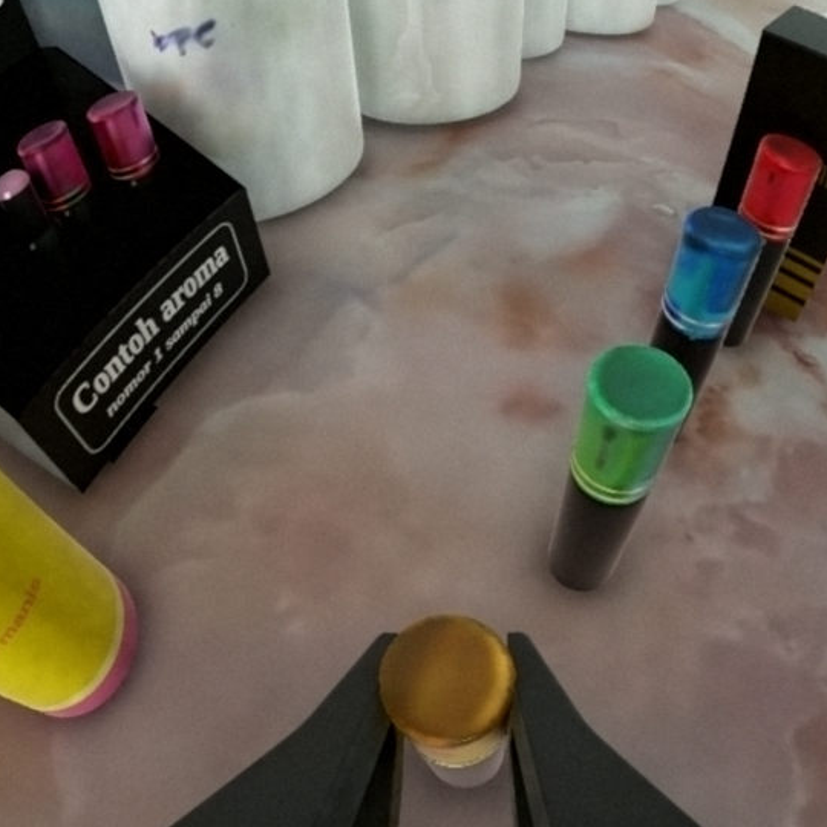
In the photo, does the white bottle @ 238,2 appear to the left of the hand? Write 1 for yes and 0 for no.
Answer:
1
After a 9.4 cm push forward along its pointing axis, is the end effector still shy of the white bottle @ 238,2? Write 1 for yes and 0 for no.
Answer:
1
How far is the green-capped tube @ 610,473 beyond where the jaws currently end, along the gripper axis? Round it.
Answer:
It's 3 cm.
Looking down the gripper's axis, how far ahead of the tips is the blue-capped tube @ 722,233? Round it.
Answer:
6 cm.
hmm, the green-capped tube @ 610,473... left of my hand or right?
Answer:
My answer: right.
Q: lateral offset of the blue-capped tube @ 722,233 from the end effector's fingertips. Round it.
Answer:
For the blue-capped tube @ 722,233: 6 cm to the right.
